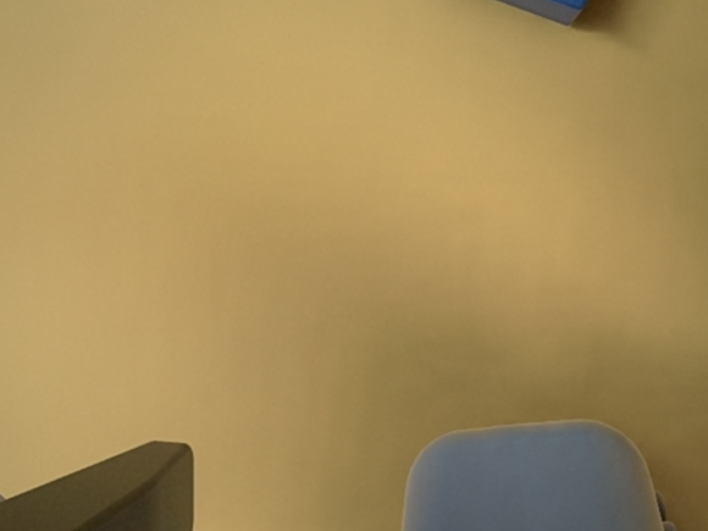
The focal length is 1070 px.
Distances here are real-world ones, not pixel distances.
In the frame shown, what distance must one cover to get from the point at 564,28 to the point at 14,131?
10.8 cm

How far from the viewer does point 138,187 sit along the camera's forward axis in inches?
8.28

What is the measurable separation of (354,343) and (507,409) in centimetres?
3.2

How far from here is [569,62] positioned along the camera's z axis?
0.652 ft

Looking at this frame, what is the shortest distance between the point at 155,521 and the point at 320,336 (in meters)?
0.115

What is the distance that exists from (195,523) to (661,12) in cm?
13.3

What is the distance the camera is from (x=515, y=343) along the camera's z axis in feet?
0.674

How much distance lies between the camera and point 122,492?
0.090 metres

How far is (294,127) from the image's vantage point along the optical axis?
206 millimetres

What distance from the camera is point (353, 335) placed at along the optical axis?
20.9 cm

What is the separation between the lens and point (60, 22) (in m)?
0.208

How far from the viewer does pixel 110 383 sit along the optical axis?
21.5 cm

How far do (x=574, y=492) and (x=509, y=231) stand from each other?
10.8cm

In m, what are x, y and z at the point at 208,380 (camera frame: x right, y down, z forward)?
(-0.029, 0.023, 0.213)

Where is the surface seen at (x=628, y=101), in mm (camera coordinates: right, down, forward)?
(51, -30, 198)

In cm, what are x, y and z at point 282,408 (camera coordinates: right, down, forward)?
(-1.4, 2.8, 21.2)

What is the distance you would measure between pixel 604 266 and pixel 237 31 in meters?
0.083

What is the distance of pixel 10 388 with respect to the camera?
218 mm
